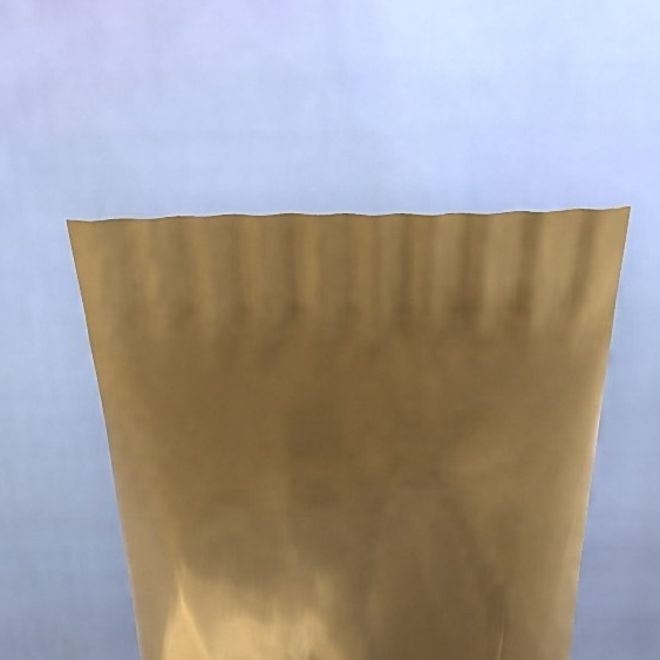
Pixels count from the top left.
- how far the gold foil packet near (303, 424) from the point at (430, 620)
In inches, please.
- 0.6 inches.
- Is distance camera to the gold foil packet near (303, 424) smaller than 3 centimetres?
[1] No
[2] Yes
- [1] No
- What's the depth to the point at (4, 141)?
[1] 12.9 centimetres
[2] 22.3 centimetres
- [1] 12.9 centimetres
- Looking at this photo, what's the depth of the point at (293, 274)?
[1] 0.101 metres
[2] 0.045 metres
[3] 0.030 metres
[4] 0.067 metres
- [4] 0.067 metres
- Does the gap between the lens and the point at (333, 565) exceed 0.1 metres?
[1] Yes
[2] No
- [2] No
